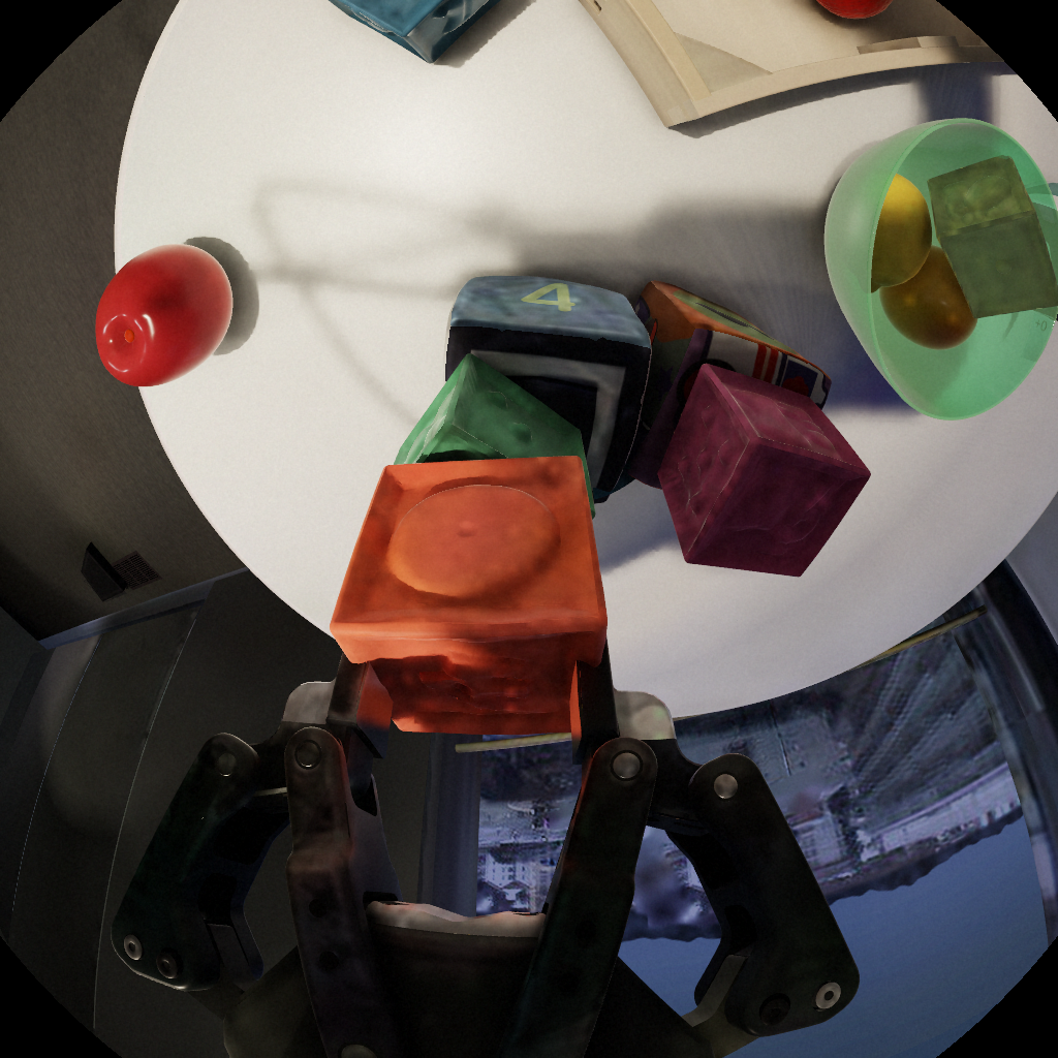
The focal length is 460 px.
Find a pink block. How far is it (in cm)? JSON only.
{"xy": [753, 510], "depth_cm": 13.7}
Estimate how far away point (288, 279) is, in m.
0.197
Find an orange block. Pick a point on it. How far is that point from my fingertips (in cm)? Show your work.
Where the fingertips would meet: at (483, 605), depth ≈ 11.5 cm
Orange block: at (430, 579), depth ≈ 9.0 cm
Ahead = object depth − fingertip depth = 9.0 − 11.5 = -2.5 cm
Right of the fingertips ≈ -0.8 cm
Down from the fingertips ≈ -0.9 cm
Distance = √(ahead² + right² + down²) = √((-2.5)² + (-0.8)² + (-0.9)²) = 2.8 cm
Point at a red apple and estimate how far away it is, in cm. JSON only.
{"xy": [157, 331], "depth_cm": 14.7}
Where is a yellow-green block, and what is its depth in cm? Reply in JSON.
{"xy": [956, 235], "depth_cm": 10.4}
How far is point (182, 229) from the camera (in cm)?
16.5
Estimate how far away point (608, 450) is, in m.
0.182
